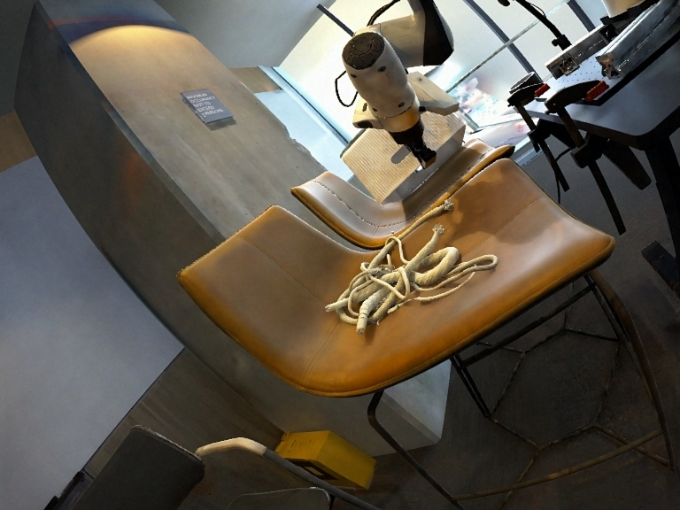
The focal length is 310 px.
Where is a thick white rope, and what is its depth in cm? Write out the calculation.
Position in the image: (442, 255)
Edge pixels: (416, 282), (455, 247)
Apparent size = √((455 - 416)² + (282 - 247)²) = 52 px
True size ≈ 8.7 cm
Distance = focal length × true size / apparent size = 310 × 8.7 / 52 = 51.9 cm
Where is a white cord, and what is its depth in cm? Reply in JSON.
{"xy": [463, 273], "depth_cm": 37.0}
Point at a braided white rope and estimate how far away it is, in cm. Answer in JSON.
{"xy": [436, 232], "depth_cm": 53.3}
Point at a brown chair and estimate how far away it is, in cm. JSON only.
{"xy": [246, 287], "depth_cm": 48.6}
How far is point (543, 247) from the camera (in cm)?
28.6
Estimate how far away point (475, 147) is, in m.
0.86
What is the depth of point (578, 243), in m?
0.23
